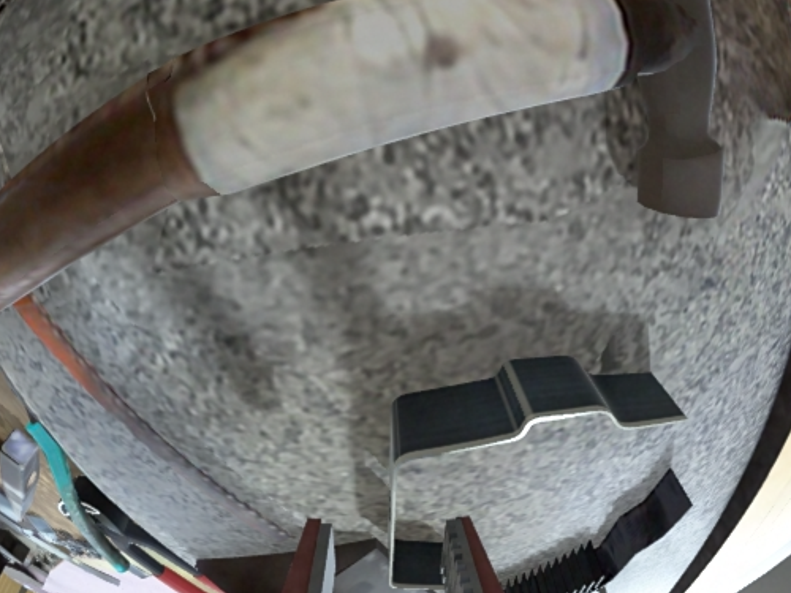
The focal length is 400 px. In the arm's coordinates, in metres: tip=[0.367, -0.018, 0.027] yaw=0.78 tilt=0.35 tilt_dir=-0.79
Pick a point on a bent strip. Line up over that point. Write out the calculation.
Bent strip: pixel (647, 524)
Going straight down, the gripper lands at: (386, 460)
Gap right in the image: about 0.126 m
Gap up in the image: about -0.054 m
Image right, in the arm's axes = (cos(yaw), sin(yaw)) = (cos(0.78), sin(0.78)) = (0.711, 0.703)
Image up, in the arm's axes = (-sin(yaw), cos(yaw)) = (-0.703, 0.711)
Move = gap right * image right + gap up * image up = 0.126 * (0.711, 0.703) + (-0.054) * (-0.703, 0.711) = (0.128, 0.050) m
New position = tip + move = (0.367, -0.018) + (0.128, 0.050) = (0.495, 0.032) m
Distance to move = sqrt(0.128^2 + 0.050^2) = 0.137 m
Lined up before moving (within 0.02 m)? 0.137 >= 0.02, so no
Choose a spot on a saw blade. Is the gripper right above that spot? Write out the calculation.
Saw blade: pixel (103, 388)
Going straight down, the gripper lands at: (386, 460)
Gap right in the image: about -0.095 m
Gap up in the image: about 0.028 m
Image right, in the arm's axes = (cos(yaw), sin(yaw)) = (cos(0.78), sin(0.78)) = (0.711, 0.703)
Image up, in the arm's axes = (-sin(yaw), cos(yaw)) = (-0.703, 0.711)
Move = gap right * image right + gap up * image up = -0.095 * (0.711, 0.703) + 0.028 * (-0.703, 0.711) = (-0.087, -0.047) m
New position = tip + move = (0.367, -0.018) + (-0.087, -0.047) = (0.280, -0.065) m
Distance to move = sqrt((-0.087)^2 + (-0.047)^2) = 0.099 m
Lined up (within 0.02 m)? 0.099 >= 0.02, so no
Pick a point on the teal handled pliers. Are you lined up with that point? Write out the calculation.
Teal handled pliers: pixel (60, 464)
Going straight down, the gripper lands at: (386, 460)
Gap right in the image: about -0.169 m
Gap up in the image: about -0.041 m
Image right, in the arm's axes = (cos(yaw), sin(yaw)) = (cos(0.78), sin(0.78)) = (0.711, 0.703)
Image up, in the arm's axes = (-sin(yaw), cos(yaw)) = (-0.703, 0.711)
Move = gap right * image right + gap up * image up = -0.169 * (0.711, 0.703) + (-0.041) * (-0.703, 0.711) = (-0.091, -0.148) m
New position = tip + move = (0.367, -0.018) + (-0.091, -0.148) = (0.276, -0.166) m
Distance to move = sqrt((-0.091)^2 + (-0.148)^2) = 0.174 m
Lined up (within 0.02 m)? 0.174 >= 0.02, so no
